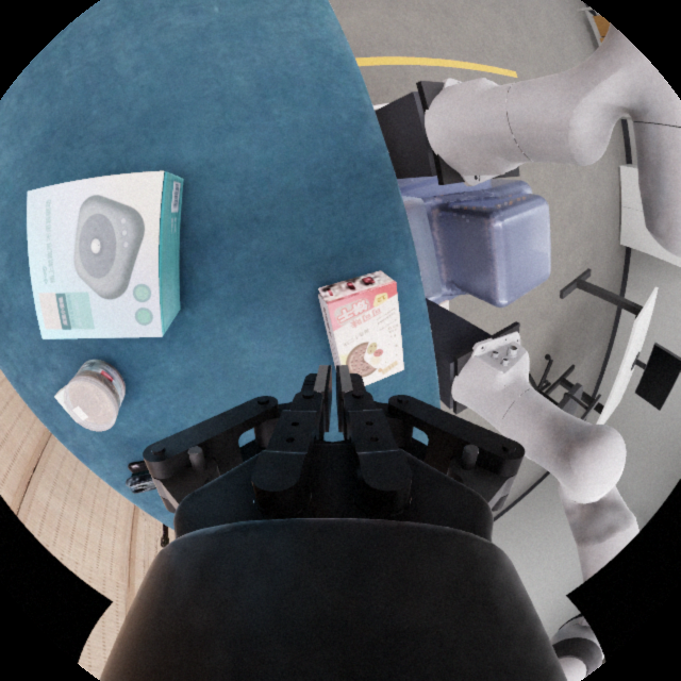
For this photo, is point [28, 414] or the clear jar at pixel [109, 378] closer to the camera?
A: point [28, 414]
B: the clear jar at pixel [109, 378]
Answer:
B
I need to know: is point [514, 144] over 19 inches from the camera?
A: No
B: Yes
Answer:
A
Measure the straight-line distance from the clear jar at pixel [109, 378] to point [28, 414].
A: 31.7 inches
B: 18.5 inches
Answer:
A
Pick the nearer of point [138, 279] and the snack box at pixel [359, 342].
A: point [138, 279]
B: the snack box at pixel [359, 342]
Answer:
A
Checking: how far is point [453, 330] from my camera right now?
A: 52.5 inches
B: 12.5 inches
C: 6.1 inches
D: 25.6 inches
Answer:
D
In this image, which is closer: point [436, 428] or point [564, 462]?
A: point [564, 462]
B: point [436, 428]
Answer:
B
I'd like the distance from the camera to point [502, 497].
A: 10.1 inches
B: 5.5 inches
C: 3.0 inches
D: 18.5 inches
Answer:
C
